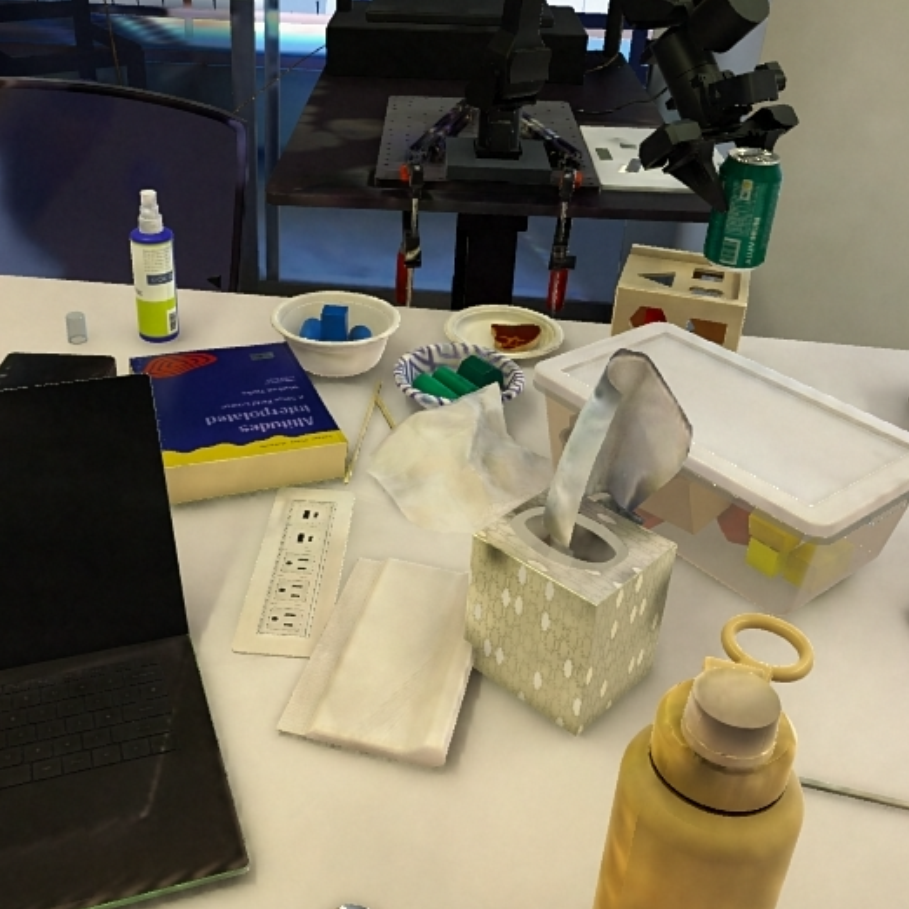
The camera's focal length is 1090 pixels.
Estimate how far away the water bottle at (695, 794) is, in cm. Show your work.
Real size ≈ 8.8 cm
Opposite edges: (618, 778), (804, 818)
Size in the image = √((804 - 618)² + (818 - 778)²) = 190 px
Depth = focal length × real size / size in the image = 1090 × 8.8 / 190 = 50.5 cm
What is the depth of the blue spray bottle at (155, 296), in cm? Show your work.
Real size ≈ 14.1 cm
Opposite edges: (151, 233), (159, 343)
Size in the image = √((159 - 151)² + (343 - 233)²) = 110 px
Depth = focal length × real size / size in the image = 1090 × 14.1 / 110 = 139.7 cm
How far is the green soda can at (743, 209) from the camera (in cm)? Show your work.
Real size ≈ 13.3 cm
Opposite edges: (731, 271), (755, 148)
Size in the image = √((755 - 731)² + (271 - 148)²) = 125 px
Depth = focal length × real size / size in the image = 1090 × 13.3 / 125 = 116.0 cm
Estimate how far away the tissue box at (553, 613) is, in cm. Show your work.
Real size ≈ 17.0 cm
Opposite edges: (503, 687), (625, 509)
Size in the image = √((625 - 503)² + (687 - 509)²) = 216 px
Depth = focal length × real size / size in the image = 1090 × 17.0 / 216 = 85.8 cm
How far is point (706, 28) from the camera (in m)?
1.122
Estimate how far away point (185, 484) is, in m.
1.049
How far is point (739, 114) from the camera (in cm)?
115.8
